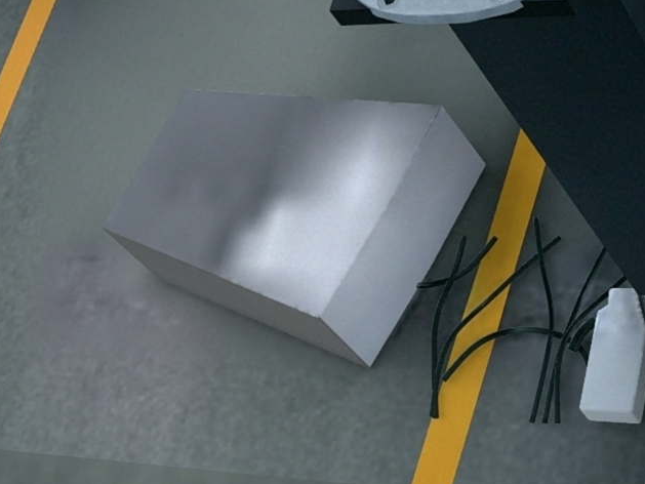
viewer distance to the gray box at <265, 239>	2.06 meters
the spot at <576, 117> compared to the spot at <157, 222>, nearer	the spot at <576, 117>
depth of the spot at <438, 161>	2.06 meters
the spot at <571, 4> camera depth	1.17 meters
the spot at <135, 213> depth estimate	2.16 meters
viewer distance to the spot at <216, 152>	2.15 meters
